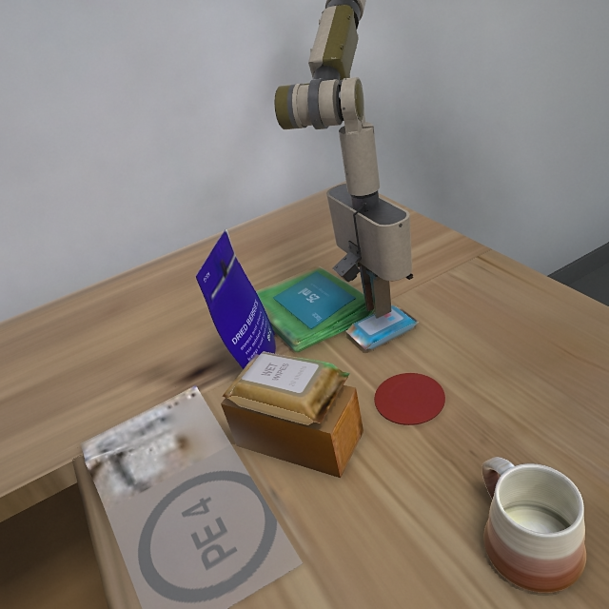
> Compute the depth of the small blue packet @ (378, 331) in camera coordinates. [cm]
82.2
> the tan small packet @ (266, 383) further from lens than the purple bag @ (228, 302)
Nope.
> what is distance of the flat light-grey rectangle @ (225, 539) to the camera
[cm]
61.4
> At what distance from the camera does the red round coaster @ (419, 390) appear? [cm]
73.7
